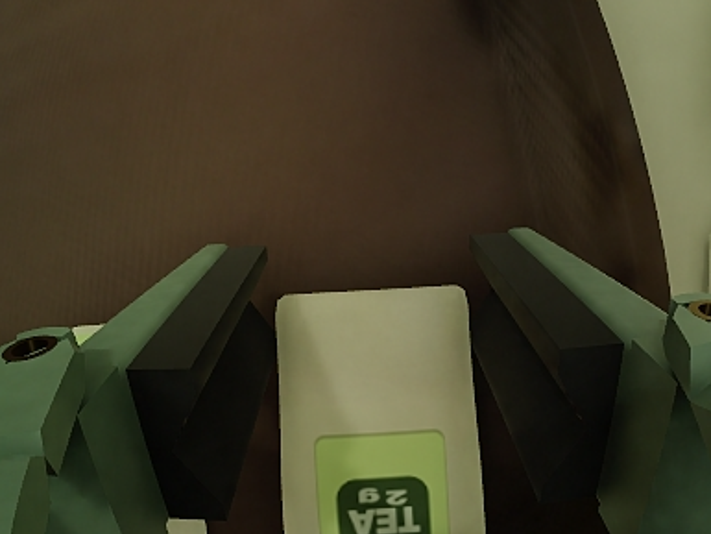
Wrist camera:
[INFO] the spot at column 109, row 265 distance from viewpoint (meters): 0.125
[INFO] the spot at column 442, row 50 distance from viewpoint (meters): 0.130
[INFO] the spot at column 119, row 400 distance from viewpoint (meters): 0.051
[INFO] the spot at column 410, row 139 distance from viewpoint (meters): 0.127
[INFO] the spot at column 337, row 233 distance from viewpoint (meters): 0.124
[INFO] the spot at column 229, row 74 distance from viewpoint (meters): 0.131
